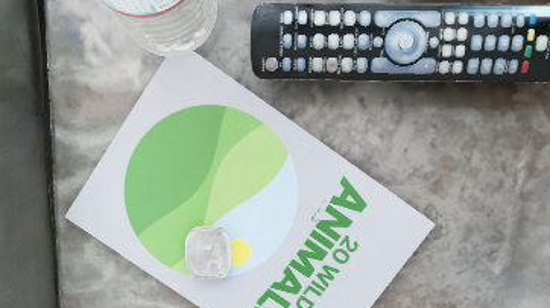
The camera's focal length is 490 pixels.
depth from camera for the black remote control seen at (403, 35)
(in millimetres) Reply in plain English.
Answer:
Approximately 309 mm.
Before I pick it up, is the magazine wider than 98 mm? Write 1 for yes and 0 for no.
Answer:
1
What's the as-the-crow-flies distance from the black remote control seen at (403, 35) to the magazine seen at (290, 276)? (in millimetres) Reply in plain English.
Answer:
~182 mm
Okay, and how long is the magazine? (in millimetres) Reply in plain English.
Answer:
I make the magazine about 228 mm.
